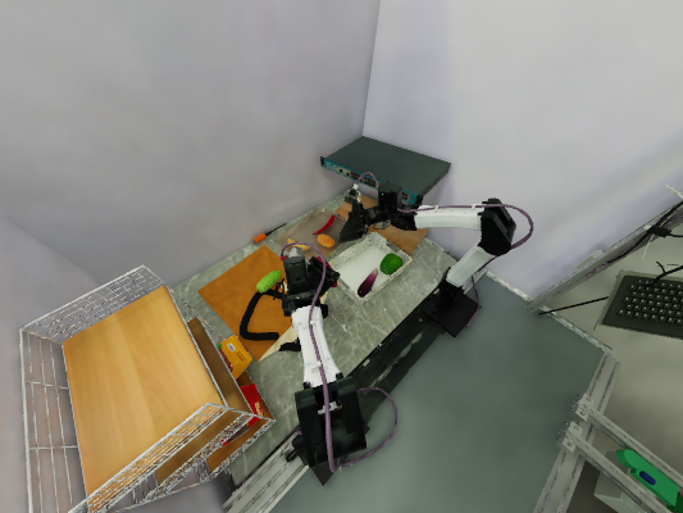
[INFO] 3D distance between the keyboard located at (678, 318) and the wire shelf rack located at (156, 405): 1125mm
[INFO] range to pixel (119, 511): 331mm
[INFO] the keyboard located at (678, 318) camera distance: 629mm
